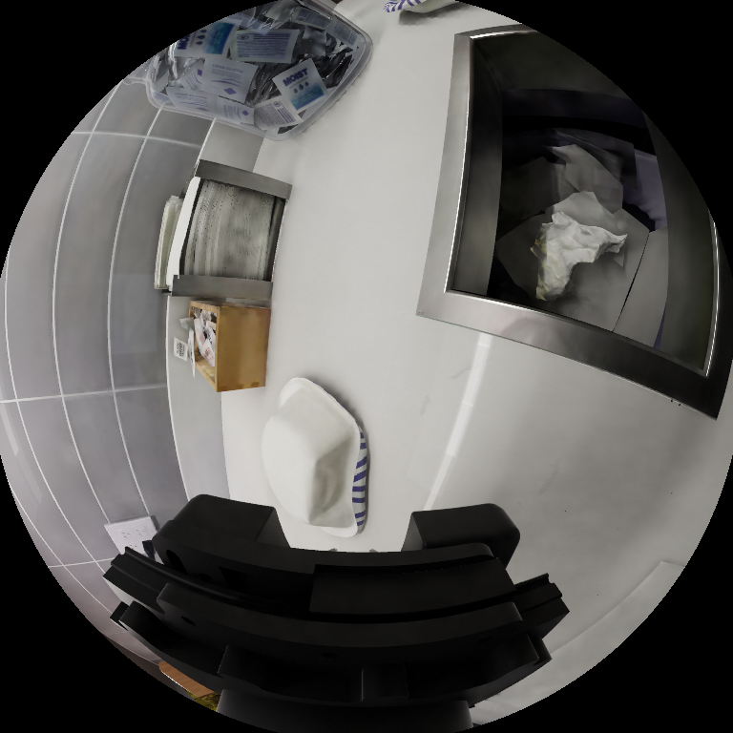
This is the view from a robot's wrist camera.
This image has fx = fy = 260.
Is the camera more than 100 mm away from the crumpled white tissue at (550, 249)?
yep
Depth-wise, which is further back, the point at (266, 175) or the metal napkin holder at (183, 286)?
The point at (266, 175), by depth.
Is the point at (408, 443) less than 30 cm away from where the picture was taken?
yep
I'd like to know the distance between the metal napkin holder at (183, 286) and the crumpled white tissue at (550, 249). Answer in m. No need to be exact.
Around 0.36 m.
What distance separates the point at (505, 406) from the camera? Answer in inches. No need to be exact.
5 in from the camera.
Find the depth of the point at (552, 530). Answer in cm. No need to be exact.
About 10 cm.
